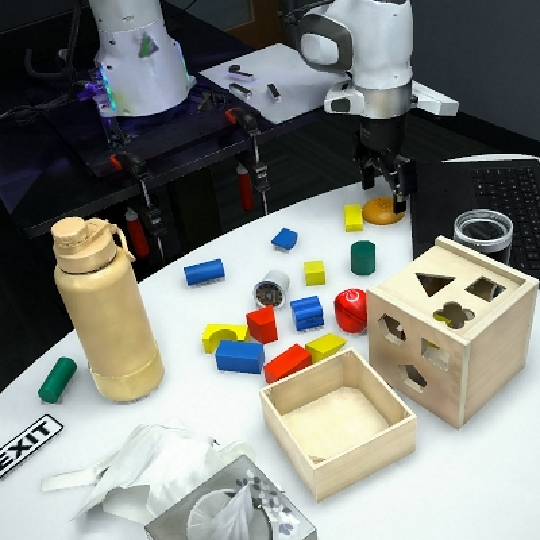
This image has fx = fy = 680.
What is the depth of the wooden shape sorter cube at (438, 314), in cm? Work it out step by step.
Actual size ≈ 20.5 cm
Opposite edges: (386, 280), (521, 370)
Apparent size = √((521 − 386)² + (370 − 280)²) = 162 px
Depth = focal length × actual size / apparent size = 680 × 20.5 / 162 = 86.0 cm
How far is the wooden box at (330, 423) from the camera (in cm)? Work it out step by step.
Actual size ≈ 14.5 cm
Opposite edges: (282, 449), (392, 391)
Apparent size = √((392 − 282)² + (449 − 391)²) = 124 px
Depth = focal length × actual size / apparent size = 680 × 14.5 / 124 = 79.5 cm
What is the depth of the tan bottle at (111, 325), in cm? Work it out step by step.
Actual size ≈ 8.8 cm
Opposite edges: (78, 337), (147, 314)
Apparent size = √((147 − 78)² + (337 − 314)²) = 73 px
Depth = focal length × actual size / apparent size = 680 × 8.8 / 73 = 82.0 cm
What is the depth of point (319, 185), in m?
2.577
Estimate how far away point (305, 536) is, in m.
0.580
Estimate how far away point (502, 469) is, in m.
0.754
